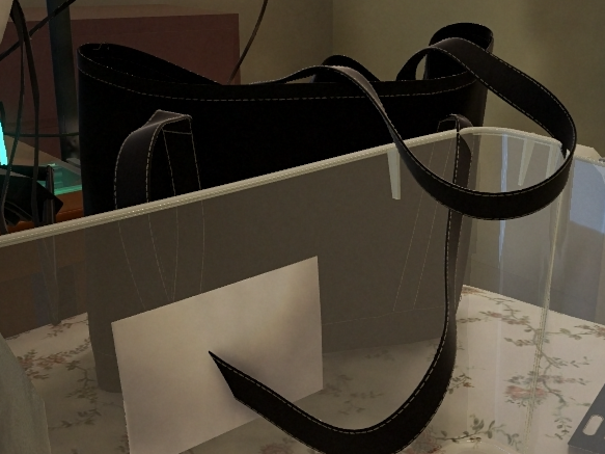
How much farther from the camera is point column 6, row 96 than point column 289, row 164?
~1.458 m
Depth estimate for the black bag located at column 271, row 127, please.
~0.641 m
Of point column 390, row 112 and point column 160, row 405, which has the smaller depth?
Point column 160, row 405
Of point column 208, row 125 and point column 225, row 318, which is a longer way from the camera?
Point column 208, row 125
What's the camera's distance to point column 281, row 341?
~0.590 m
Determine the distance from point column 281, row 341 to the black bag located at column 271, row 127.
~0.159 m
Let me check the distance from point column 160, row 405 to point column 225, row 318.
~0.066 m
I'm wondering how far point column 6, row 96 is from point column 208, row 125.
~1.621 m
